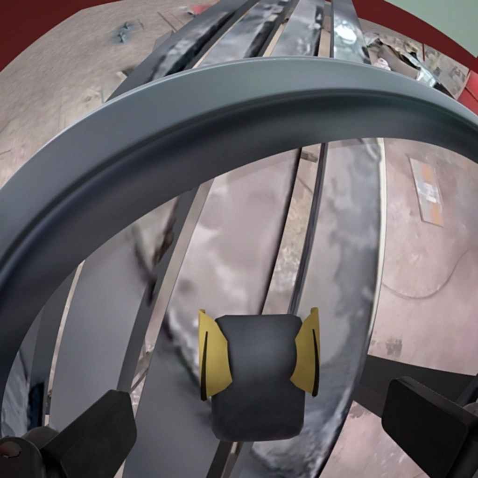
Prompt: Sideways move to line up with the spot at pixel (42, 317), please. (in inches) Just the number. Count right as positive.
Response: -6.0

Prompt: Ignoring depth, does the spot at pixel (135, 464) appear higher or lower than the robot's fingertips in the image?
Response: lower

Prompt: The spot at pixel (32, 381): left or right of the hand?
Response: left

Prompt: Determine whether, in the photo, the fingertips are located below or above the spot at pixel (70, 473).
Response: above

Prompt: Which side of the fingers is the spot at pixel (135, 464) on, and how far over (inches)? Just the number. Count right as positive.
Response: -3.0

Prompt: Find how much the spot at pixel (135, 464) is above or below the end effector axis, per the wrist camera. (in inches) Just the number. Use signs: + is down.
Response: 3.3

